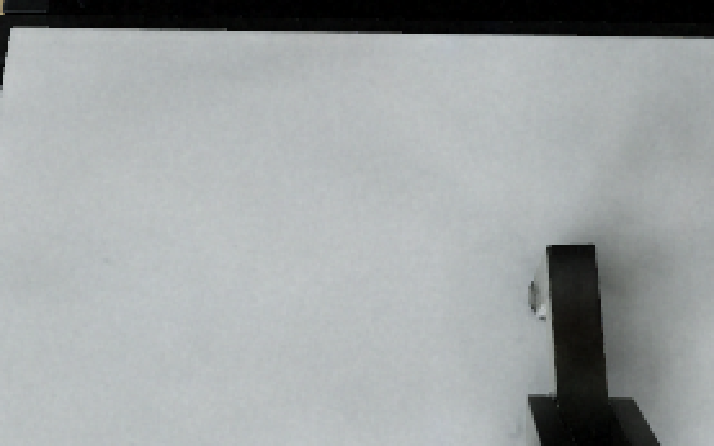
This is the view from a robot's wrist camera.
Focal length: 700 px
Which one is more in the foreground, the spot at [109, 176] or the spot at [197, 21]?
a. the spot at [197, 21]
b. the spot at [109, 176]

b.

Which one is more in the foreground, the spot at [694, 320] or the spot at [326, 163]?
a. the spot at [694, 320]
b. the spot at [326, 163]

a.

Which one is more in the foreground, the spot at [635, 377] or the spot at [246, 27]?
a. the spot at [635, 377]
b. the spot at [246, 27]

a.

What's the distance from my viewpoint to the spot at [279, 65]?
a. 1.175m
b. 0.386m
c. 0.673m
d. 0.221m

d.

